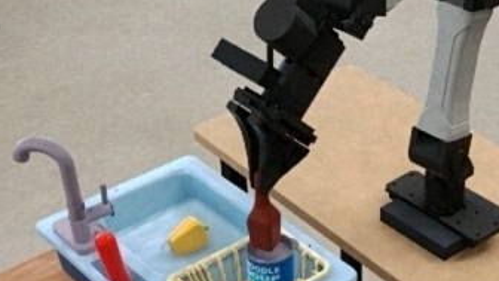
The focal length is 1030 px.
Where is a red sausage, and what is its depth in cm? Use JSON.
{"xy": [115, 257], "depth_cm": 130.7}
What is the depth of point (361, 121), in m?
1.878
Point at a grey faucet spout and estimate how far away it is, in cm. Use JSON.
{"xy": [21, 147], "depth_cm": 133.0}
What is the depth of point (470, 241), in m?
1.531
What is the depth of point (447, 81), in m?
1.447
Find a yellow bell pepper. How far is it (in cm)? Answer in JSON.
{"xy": [195, 229], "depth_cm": 145.8}
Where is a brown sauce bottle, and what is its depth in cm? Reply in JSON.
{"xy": [265, 211], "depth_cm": 127.8}
